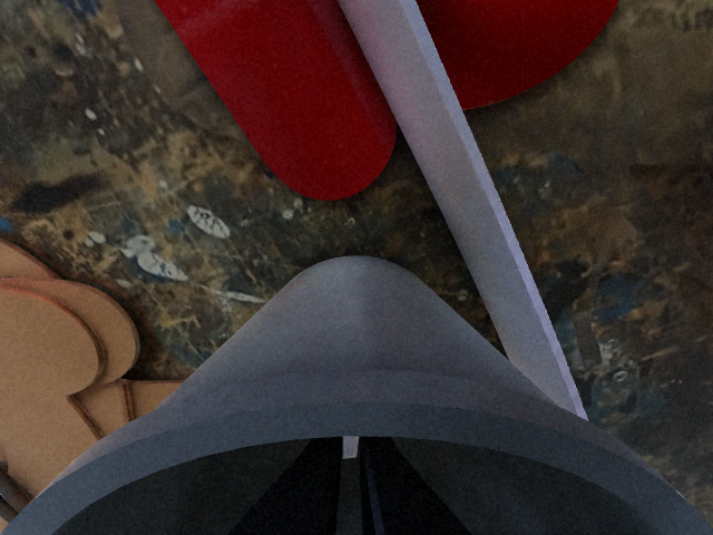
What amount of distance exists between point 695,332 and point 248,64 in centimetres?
27.0

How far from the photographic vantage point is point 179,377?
0.157 meters

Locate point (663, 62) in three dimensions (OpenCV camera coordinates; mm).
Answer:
(131, -87, 113)

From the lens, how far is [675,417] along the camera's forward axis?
168 mm

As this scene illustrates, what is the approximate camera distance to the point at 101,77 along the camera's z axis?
0.371ft

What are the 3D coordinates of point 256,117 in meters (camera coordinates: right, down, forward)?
(-0.043, -0.065, 0.115)

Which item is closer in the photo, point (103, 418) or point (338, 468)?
point (338, 468)

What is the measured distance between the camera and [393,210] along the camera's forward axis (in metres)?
0.130

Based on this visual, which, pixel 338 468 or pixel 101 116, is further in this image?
pixel 101 116

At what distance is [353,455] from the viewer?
0.102 meters

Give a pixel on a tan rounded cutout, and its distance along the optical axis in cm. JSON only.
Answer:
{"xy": [22, 262], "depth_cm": 13.0}

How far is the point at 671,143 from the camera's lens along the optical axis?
12.2 centimetres

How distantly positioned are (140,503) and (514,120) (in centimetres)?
18.1

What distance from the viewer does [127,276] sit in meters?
0.139

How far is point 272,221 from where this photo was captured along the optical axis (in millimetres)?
131

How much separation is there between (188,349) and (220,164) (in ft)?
0.342

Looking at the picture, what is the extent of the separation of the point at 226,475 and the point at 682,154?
23.7 cm
